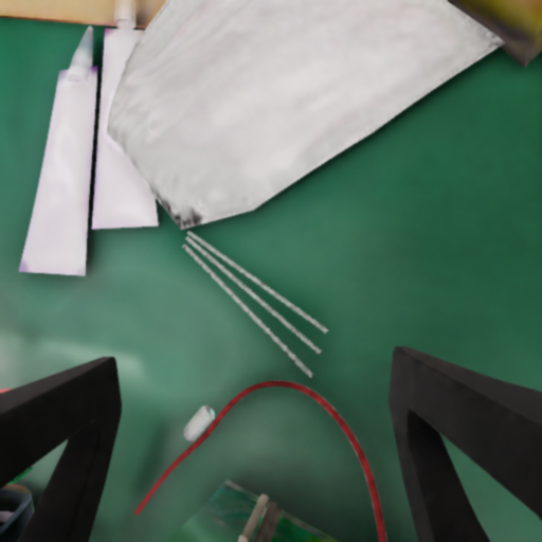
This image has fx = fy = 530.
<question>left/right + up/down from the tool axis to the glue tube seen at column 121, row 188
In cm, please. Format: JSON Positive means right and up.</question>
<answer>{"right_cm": -7.1, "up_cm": 0.4}</answer>
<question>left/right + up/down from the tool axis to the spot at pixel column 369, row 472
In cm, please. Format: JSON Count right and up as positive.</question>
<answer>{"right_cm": 3.7, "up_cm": -6.4}</answer>
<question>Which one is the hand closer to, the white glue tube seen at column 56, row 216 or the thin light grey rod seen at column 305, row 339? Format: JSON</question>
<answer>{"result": "thin light grey rod"}</answer>
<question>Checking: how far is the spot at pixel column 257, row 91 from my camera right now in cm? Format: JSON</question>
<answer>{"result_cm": 23.8}</answer>
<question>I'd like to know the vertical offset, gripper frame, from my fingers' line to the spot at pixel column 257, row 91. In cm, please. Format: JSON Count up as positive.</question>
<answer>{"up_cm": 5.0}</answer>
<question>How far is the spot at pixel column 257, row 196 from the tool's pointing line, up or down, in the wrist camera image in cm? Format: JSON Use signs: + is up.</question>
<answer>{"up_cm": 0.3}</answer>
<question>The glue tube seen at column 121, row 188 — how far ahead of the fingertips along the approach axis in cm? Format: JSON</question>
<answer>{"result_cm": 16.4}</answer>
